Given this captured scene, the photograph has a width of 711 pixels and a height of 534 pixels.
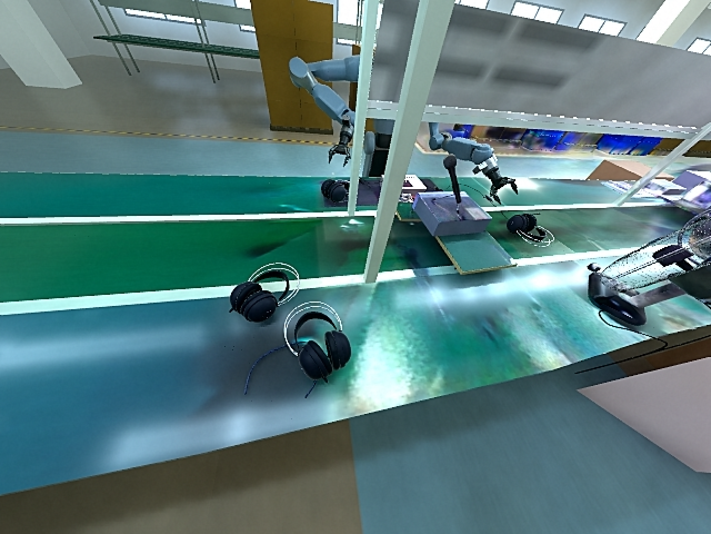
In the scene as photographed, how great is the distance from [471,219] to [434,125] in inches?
33.02

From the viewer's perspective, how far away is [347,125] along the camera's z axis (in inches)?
45.07

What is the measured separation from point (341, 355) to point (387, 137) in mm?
1407

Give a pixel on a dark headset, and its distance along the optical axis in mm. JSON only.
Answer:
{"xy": [524, 221], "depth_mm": 1085}

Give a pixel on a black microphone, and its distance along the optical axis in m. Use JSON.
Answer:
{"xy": [448, 165], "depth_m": 0.922}

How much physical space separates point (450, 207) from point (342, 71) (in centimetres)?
94.7

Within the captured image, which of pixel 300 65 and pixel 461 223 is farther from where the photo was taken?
pixel 300 65

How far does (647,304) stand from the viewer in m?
0.810

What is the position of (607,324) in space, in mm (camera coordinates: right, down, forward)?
(963, 219, 800)

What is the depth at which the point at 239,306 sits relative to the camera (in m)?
0.617

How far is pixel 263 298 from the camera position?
621 mm

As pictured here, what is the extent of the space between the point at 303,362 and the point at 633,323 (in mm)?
1228

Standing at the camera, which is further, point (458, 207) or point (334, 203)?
point (334, 203)

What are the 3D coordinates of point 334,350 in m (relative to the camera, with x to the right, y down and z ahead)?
(-0.053, 0.215, 0.535)

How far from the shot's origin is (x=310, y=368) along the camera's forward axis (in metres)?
0.515

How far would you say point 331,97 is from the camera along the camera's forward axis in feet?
3.764

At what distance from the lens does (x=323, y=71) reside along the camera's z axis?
3.675 feet

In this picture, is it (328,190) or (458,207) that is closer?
(458,207)

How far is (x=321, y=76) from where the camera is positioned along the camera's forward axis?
1142 mm
